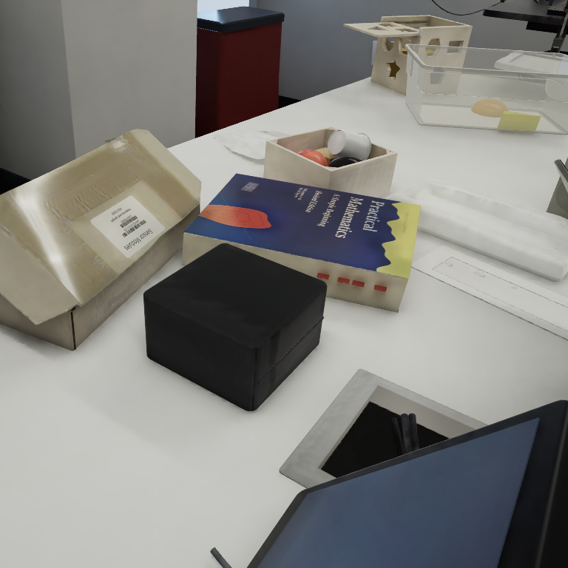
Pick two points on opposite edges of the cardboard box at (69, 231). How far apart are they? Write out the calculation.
True size ≈ 14.7 cm
Opposite edges: (24, 183), (131, 296)
Size in the image = √((131 - 24)² + (296 - 183)²) = 156 px
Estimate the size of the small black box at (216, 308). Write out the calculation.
True size ≈ 14.3 cm
Opposite edges: (162, 280), (306, 357)
Size in the image = √((306 - 162)² + (357 - 280)²) = 163 px
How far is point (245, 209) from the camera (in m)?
0.69
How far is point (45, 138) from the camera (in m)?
2.22
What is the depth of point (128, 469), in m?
0.42
